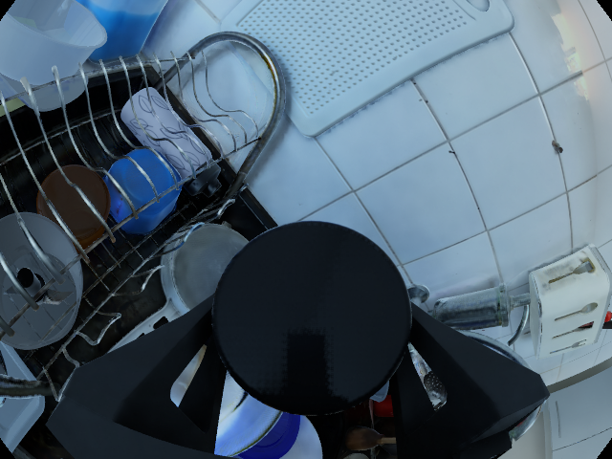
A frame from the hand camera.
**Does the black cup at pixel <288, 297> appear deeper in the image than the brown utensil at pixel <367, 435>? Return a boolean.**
false

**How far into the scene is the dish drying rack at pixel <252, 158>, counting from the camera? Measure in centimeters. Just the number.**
33.8

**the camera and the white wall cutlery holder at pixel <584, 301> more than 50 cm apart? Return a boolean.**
false

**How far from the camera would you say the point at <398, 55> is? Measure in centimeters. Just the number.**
23.5

